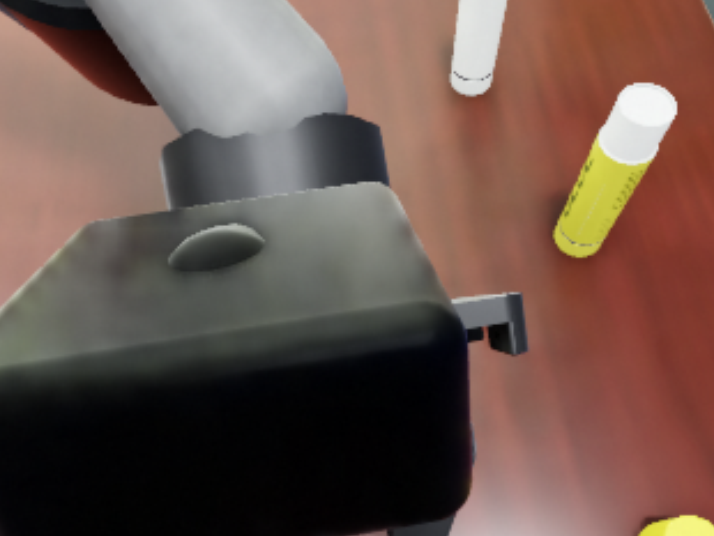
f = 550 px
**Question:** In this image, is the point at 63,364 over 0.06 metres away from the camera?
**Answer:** No.

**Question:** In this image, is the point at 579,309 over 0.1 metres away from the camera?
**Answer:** Yes.

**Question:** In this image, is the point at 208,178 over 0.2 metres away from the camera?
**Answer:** No.

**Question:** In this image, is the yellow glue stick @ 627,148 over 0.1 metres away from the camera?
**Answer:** Yes.

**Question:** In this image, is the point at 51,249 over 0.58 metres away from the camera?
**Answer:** No.

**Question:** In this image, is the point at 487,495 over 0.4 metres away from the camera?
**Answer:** No.

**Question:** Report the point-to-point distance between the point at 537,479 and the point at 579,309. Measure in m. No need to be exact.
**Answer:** 0.09 metres.

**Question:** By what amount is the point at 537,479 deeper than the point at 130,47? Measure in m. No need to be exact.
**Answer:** 0.10 metres.

